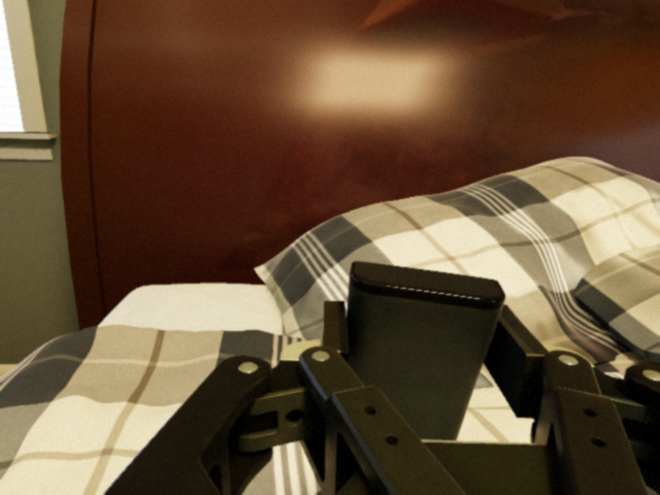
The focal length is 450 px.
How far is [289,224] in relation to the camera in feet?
3.102

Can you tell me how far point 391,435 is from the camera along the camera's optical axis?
3.34 inches

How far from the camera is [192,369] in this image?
0.495 m

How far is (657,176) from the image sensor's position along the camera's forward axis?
0.961 meters

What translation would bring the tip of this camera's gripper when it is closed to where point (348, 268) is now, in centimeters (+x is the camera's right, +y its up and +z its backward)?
(-0.4, -0.2, -48.9)

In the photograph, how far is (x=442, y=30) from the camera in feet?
3.099

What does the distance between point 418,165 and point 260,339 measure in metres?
0.549

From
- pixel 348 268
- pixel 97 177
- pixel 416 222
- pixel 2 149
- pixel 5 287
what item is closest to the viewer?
pixel 348 268

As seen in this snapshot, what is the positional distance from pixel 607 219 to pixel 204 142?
739 mm

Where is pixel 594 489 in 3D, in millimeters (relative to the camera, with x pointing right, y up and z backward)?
(43, -39, -73)

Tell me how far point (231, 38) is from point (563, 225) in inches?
28.41

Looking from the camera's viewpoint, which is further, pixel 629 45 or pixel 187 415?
pixel 629 45

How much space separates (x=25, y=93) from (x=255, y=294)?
99.1 cm

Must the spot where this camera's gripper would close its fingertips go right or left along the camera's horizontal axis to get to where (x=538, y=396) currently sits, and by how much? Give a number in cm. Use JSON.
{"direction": "right", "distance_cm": 2.9}

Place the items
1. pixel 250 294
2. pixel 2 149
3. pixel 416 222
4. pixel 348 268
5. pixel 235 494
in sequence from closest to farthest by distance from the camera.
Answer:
1. pixel 235 494
2. pixel 348 268
3. pixel 416 222
4. pixel 250 294
5. pixel 2 149

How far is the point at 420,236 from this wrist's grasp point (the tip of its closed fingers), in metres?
0.523

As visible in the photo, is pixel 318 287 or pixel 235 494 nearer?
pixel 235 494

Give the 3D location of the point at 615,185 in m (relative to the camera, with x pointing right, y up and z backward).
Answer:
(0.477, 0.104, -0.759)

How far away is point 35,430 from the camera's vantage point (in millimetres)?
388

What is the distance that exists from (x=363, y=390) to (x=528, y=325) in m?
0.539

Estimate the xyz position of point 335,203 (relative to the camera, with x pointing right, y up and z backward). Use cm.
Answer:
(1.2, 9.1, -94.1)

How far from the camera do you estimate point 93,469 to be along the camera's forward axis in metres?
0.352

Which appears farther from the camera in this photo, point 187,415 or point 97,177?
point 97,177

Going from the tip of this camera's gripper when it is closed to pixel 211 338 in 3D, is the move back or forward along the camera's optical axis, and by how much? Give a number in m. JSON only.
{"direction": "forward", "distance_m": 0.371}

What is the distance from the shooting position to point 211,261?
956 millimetres

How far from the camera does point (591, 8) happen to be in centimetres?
97.2

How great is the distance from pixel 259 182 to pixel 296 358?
0.827m
